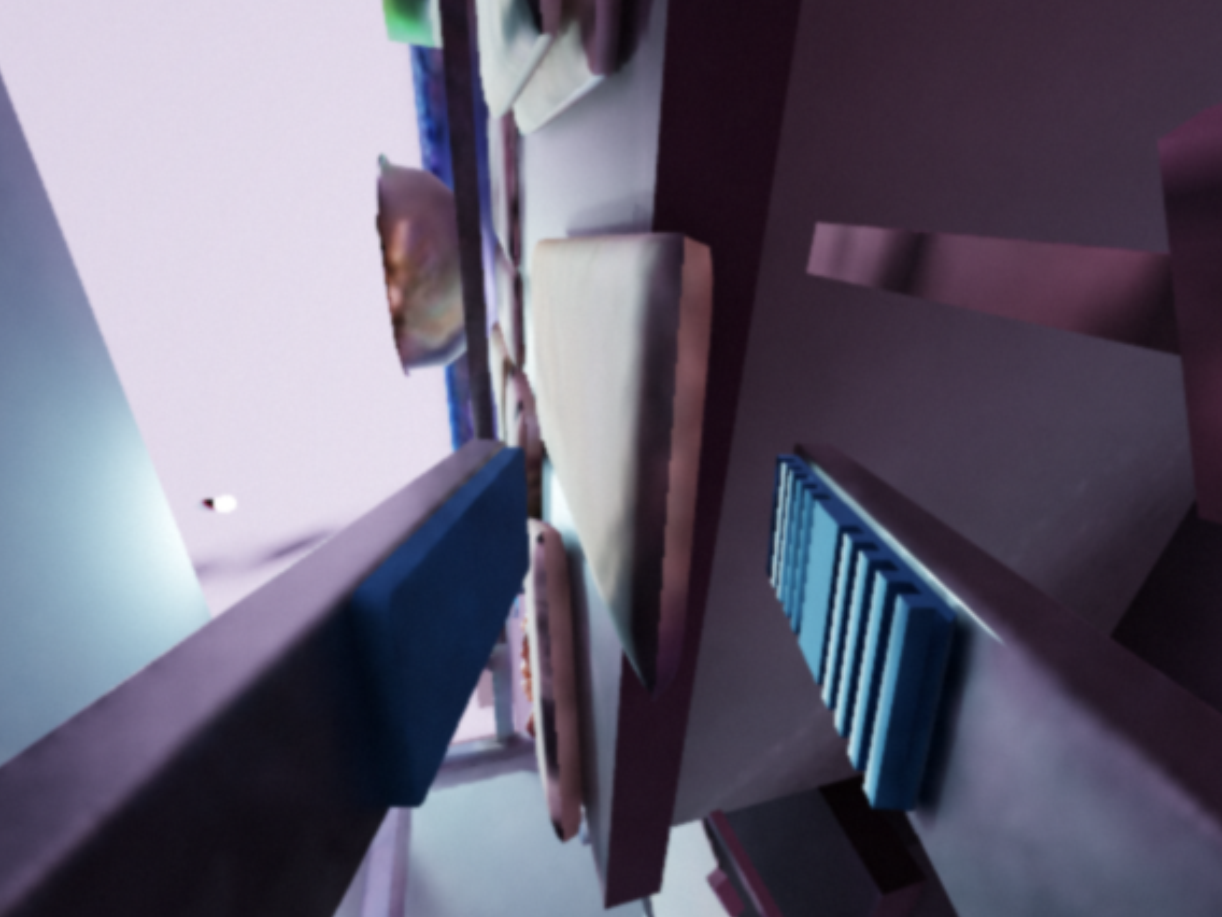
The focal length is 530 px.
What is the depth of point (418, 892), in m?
1.086
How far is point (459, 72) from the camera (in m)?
0.509
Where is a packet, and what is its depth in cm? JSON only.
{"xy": [624, 438], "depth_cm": 10.7}
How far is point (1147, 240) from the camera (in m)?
0.197
